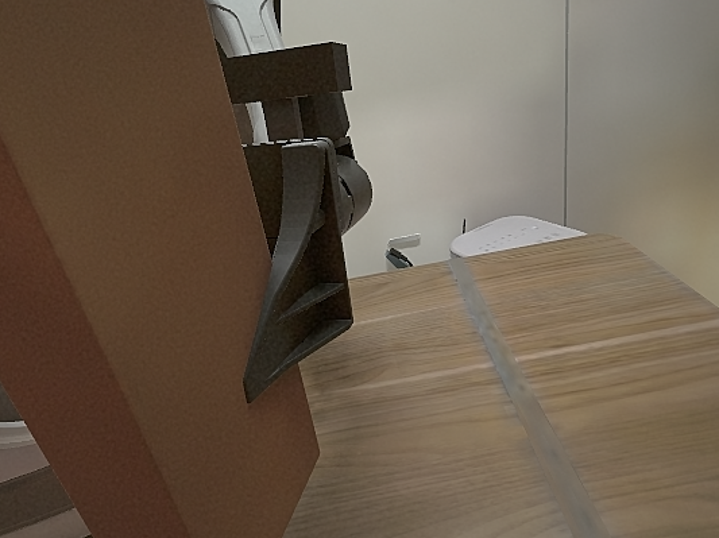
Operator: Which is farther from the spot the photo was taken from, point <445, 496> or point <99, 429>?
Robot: point <445, 496>
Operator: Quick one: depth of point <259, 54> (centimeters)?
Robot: 26.9
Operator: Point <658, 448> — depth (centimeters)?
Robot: 33.8
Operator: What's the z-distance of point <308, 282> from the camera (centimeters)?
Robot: 26.0
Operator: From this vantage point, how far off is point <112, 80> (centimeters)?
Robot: 14.5
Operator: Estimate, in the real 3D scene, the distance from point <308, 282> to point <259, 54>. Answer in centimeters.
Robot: 12.8
